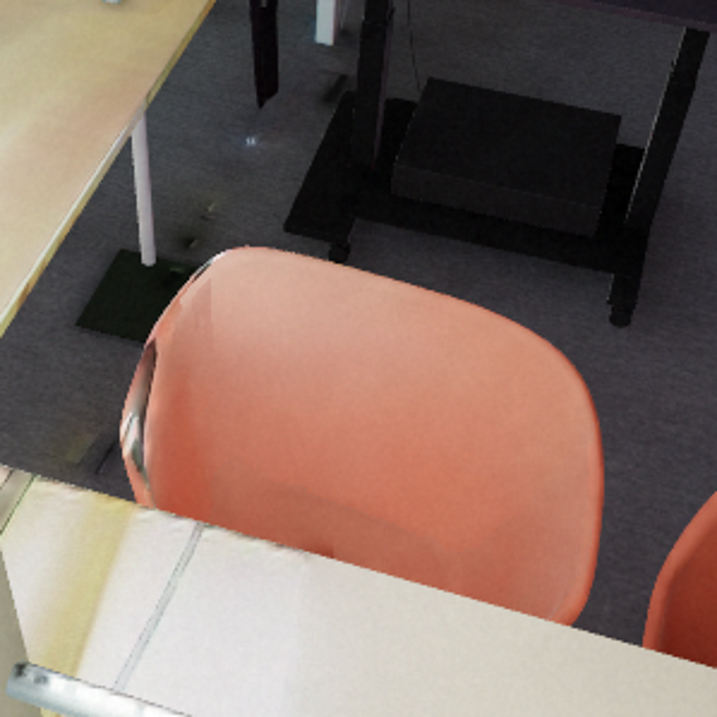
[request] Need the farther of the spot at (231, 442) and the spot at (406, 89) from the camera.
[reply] the spot at (406, 89)
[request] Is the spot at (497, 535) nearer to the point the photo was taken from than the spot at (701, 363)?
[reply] yes
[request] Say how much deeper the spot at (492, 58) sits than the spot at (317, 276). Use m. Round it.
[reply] 1.7 m
